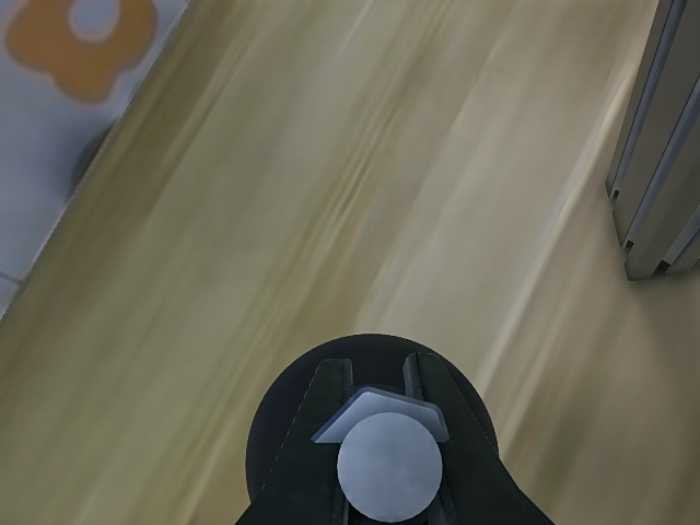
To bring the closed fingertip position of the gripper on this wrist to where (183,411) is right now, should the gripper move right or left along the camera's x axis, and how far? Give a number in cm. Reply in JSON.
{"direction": "left", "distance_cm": 10.1}

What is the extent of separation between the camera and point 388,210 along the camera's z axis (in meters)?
0.390

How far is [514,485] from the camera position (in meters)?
0.072

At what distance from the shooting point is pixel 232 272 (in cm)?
40.4

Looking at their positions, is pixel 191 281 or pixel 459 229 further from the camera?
pixel 191 281

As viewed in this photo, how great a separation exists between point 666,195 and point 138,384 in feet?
0.989

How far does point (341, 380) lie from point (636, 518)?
0.279 meters

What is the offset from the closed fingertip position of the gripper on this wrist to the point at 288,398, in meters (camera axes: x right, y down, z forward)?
(-0.018, 0.010, 0.037)

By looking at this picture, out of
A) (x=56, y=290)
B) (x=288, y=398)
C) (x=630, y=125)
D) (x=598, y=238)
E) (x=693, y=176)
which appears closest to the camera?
(x=288, y=398)

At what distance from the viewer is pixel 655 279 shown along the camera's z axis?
13.55 inches

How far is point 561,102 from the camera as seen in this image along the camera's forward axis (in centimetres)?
38.3

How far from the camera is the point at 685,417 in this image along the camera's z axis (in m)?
0.323

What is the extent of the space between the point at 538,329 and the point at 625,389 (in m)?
0.050

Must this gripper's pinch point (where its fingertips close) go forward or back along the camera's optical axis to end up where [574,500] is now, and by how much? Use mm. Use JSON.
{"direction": "forward", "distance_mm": 217}

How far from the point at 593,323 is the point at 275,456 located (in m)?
0.250

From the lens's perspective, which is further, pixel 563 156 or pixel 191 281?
pixel 191 281

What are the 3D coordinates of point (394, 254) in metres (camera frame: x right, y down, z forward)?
(0.025, -0.005, 0.382)

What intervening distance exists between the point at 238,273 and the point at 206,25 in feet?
0.599

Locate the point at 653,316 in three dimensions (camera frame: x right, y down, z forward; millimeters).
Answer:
(154, 27, 339)

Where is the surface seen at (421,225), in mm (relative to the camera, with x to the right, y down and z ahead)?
(41, -21, 383)

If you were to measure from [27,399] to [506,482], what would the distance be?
1.339 ft

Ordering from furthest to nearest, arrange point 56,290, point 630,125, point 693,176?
1. point 56,290
2. point 630,125
3. point 693,176

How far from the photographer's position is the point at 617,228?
350 mm

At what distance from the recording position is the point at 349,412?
0.081 m

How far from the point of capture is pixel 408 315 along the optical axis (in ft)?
1.215

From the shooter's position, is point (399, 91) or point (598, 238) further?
point (399, 91)

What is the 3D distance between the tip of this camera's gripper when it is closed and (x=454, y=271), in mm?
269
